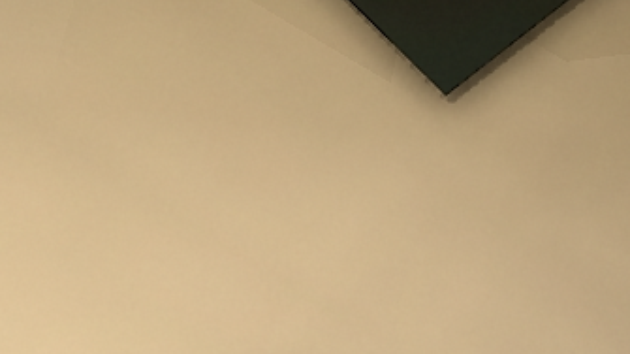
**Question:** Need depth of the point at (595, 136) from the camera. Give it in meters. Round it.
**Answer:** Around 0.89 metres

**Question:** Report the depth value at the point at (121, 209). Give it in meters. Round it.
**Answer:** Around 0.89 metres

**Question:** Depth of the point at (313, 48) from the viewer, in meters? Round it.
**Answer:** Around 0.91 metres

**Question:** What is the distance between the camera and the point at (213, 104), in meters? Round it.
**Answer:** Around 0.90 metres

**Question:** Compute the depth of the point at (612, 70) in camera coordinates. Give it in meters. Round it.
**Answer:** Around 0.90 metres

